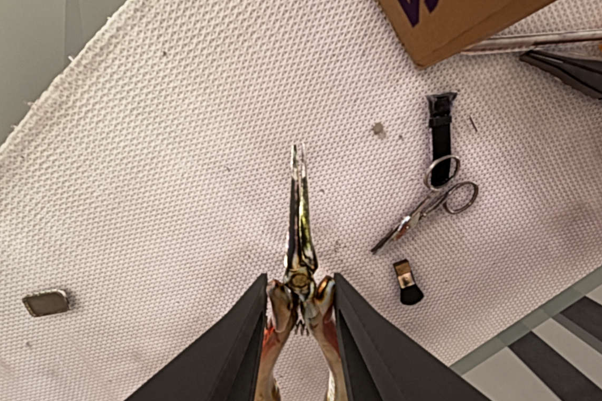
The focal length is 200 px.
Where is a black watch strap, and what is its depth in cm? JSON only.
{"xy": [439, 147], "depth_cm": 13.3}
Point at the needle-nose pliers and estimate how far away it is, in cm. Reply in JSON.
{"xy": [335, 398], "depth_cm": 10.3}
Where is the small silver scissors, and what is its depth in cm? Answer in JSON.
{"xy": [413, 218], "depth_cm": 14.4}
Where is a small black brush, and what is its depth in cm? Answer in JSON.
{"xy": [412, 290], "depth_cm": 15.8}
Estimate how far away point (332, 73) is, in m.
0.12
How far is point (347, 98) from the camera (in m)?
0.13
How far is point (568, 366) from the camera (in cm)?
27.8
